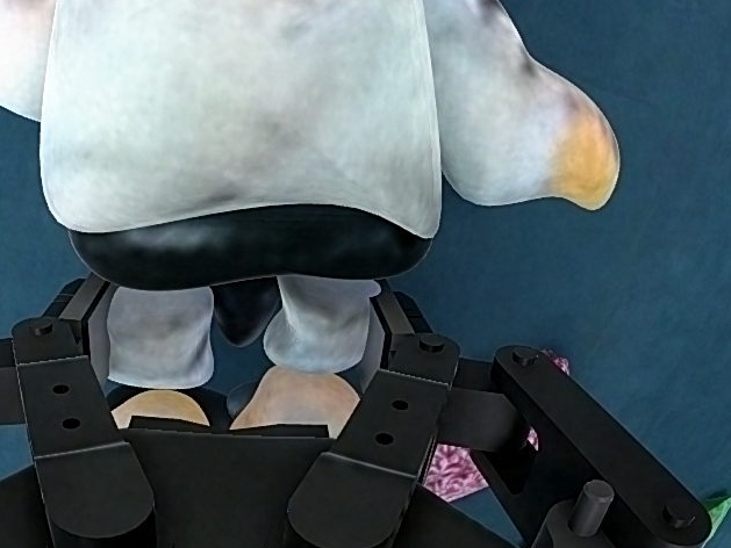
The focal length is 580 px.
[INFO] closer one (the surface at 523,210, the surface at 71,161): surface at 71,161
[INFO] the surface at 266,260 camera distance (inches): 4.5
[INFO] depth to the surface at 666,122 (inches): 9.4
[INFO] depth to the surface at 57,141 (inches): 3.6
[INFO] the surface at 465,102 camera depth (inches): 4.4
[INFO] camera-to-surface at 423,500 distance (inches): 2.9
